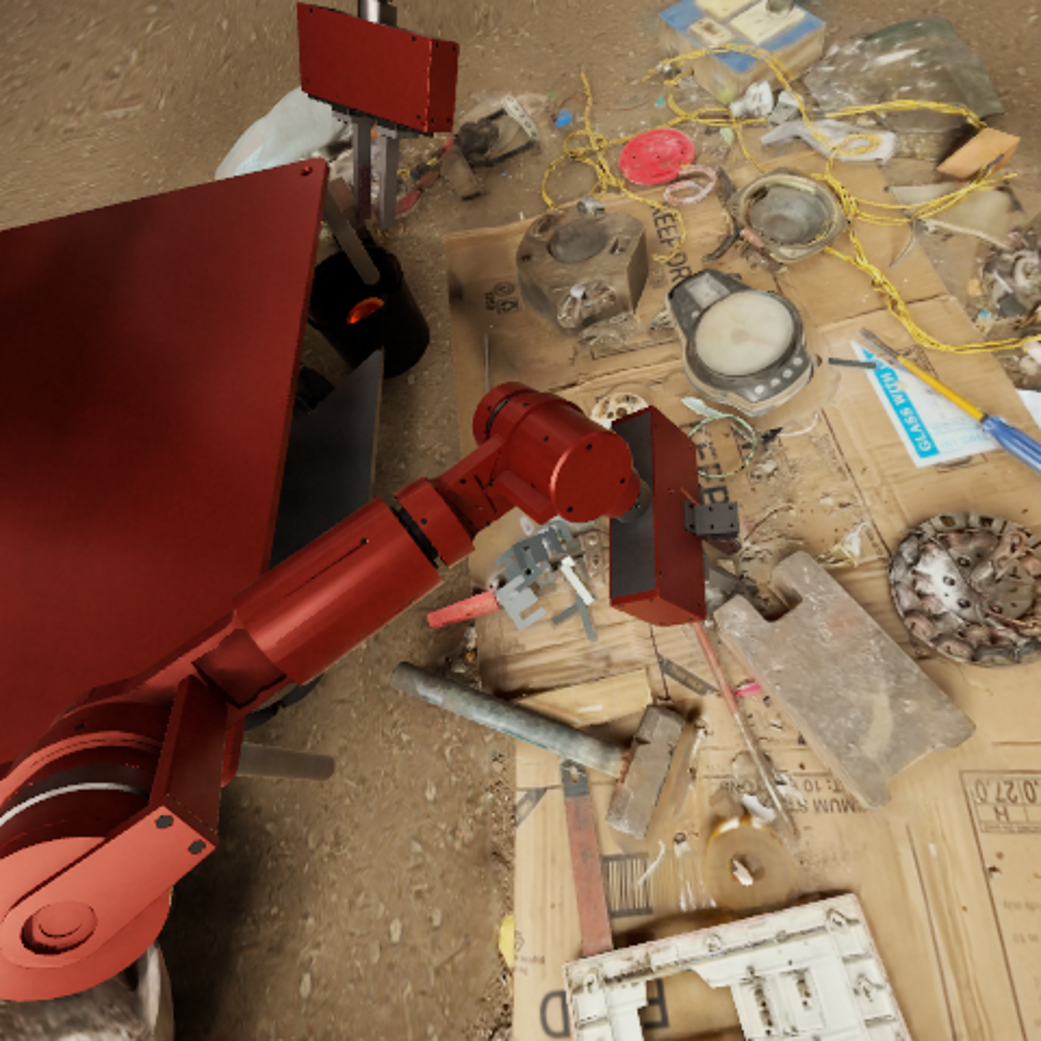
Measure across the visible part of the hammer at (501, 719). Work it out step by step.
True span ≈ 26.6 cm
Edge pixels: (390, 679), (665, 778)
Span in the image = sqrt((665 - 390)^2 + (778 - 679)^2) = 292 px
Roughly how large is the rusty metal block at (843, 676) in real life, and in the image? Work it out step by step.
True span ≈ 19.2 cm
Edge pixels: (767, 582), (914, 763)
Span in the image = sqrt((914 - 767)^2 + (763 - 582)^2) = 233 px
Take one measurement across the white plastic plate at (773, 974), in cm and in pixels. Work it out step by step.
True span ≈ 24.7 cm
Edge pixels: (562, 967), (884, 967)
Span in the image = 884 - 562 = 322 px
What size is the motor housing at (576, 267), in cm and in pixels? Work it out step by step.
True span ≈ 16.6 cm
Edge pixels: (518, 290), (646, 240)
Span in the image = sqrt((646 - 518)^2 + (290 - 240)^2) = 137 px
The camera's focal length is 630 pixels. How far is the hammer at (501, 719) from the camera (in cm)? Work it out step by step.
Depth = focal length * true span / span in the image = 630 * 26.6 / 292 = 57.4 cm
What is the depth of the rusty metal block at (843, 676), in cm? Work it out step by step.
Depth = focal length * true span / span in the image = 630 * 19.2 / 233 = 51.9 cm
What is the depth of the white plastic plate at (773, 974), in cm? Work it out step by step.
Depth = focal length * true span / span in the image = 630 * 24.7 / 322 = 48.3 cm
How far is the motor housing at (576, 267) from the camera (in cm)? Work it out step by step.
Depth = focal length * true span / span in the image = 630 * 16.6 / 137 = 76.3 cm
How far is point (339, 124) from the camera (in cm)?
98.0
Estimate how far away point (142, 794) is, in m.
0.24
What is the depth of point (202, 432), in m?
0.48
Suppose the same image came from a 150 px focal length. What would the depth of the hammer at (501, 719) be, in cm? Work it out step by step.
Depth = focal length * true span / span in the image = 150 * 26.6 / 292 = 13.7 cm
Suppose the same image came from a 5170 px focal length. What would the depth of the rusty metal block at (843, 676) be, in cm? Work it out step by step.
Depth = focal length * true span / span in the image = 5170 * 19.2 / 233 = 426.0 cm
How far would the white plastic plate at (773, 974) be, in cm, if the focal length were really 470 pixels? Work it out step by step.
Depth = focal length * true span / span in the image = 470 * 24.7 / 322 = 36.1 cm
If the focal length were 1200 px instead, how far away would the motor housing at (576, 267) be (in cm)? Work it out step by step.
Depth = focal length * true span / span in the image = 1200 * 16.6 / 137 = 145.4 cm
